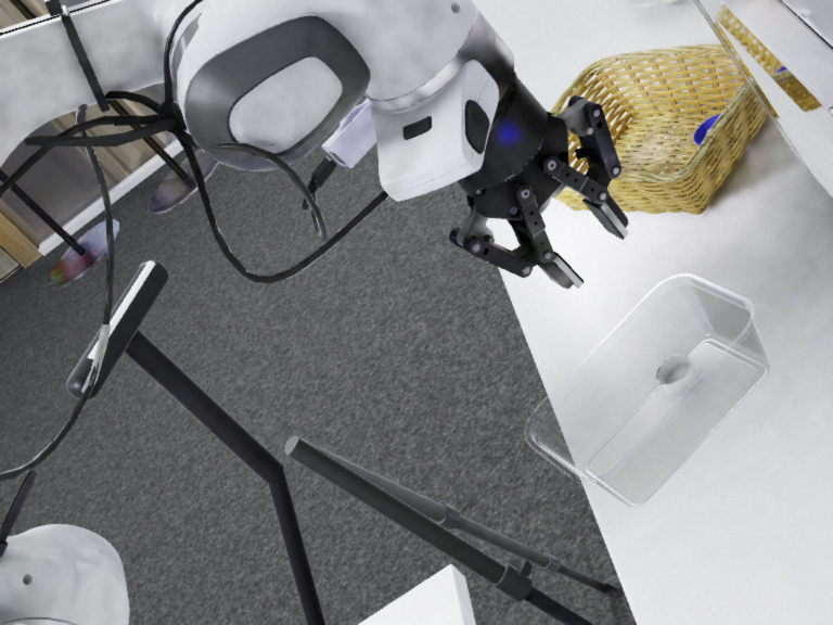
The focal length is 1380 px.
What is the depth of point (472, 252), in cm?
91.5
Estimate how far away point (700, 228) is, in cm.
114.3
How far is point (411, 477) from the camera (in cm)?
279.2
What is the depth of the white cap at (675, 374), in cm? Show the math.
Real size ~ 2.9 cm
Opposite edges: (660, 385), (693, 362)
Size in pixels = sqrt((693 - 660)**2 + (385 - 362)**2) = 40 px
Distance = focal length * real size / size in pixels = 1380 * 2.9 / 40 = 100.0 cm
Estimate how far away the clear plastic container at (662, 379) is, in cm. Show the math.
Real size ~ 17.6 cm
Opposite edges: (570, 477), (743, 295)
Size in pixels = sqrt((743 - 570)**2 + (477 - 295)**2) = 251 px
Distance = focal length * real size / size in pixels = 1380 * 17.6 / 251 = 96.8 cm
